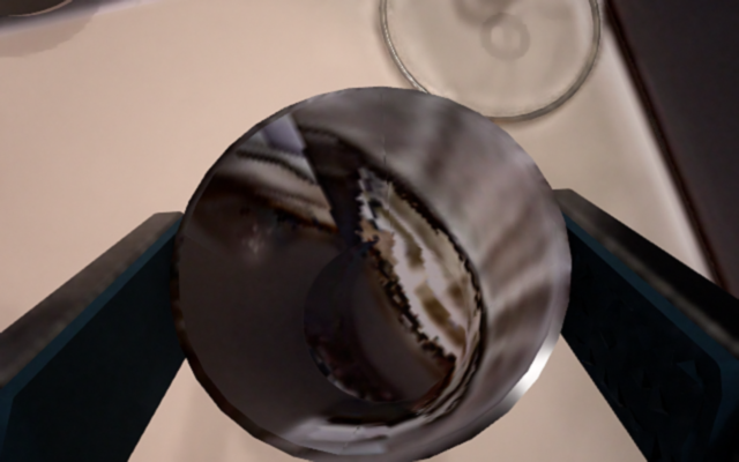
Prompt: For this photo, is the medium cup at pixel (404,251) or the spot at (254,268) closer to the camera? Use a full sentence.
Response: Of the spot at (254,268) and the medium cup at pixel (404,251), the one nearer the lens is the spot at (254,268).

Prompt: The spot at (440,370) vs the spot at (259,149): is the first one farther from the camera? Answer yes or no.
Response: yes

Prompt: checking depth order, the spot at (132,343) or the spot at (359,178) nearer the camera? Use a full sentence.
Response: From the camera's viewpoint, the closer of the spot at (132,343) and the spot at (359,178) is the spot at (132,343).

Prompt: Measure how far the medium cup at pixel (404,251) and the spot at (325,312) are from each other. Use centimeters. Use a full sentence.
Response: Taking depth into account, the medium cup at pixel (404,251) and the spot at (325,312) are 2.5 cm apart.

Prompt: Distance from camera to the spot at (325,312): does it exceed 20 cm? Answer yes or no.
Response: no

Prompt: Please tell me the depth of the spot at (460,287) as seen from the camera. Use centimeters. Tell me briefly.
Response: The spot at (460,287) is at a depth of 11.8 cm.

Prompt: What is the direct line distance between the spot at (259,149) and the spot at (440,370) (centimeters)? Use a full sentence.
Response: distance from the spot at (259,149) to the spot at (440,370) is roughly 6.4 cm

